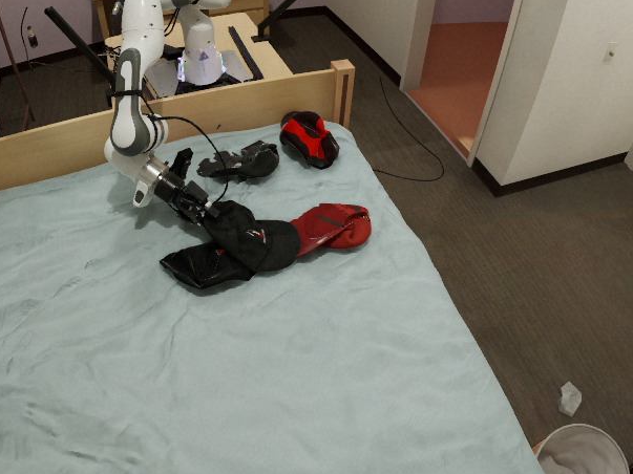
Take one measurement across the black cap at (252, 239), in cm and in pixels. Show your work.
Real span ≈ 25.6 cm
Opposite edges: (202, 220), (296, 257)
Span in pixels = sqrt((296 - 202)^2 + (257 - 220)^2) = 101 px
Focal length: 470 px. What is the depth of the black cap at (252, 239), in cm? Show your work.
Distance = focal length * real span / span in pixels = 470 * 25.6 / 101 = 119.1 cm
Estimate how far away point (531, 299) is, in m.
2.007
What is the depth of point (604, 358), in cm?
176.1
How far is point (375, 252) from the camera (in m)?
1.217
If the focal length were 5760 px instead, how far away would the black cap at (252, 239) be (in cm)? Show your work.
Distance = focal length * real span / span in pixels = 5760 * 25.6 / 101 = 1460.0 cm
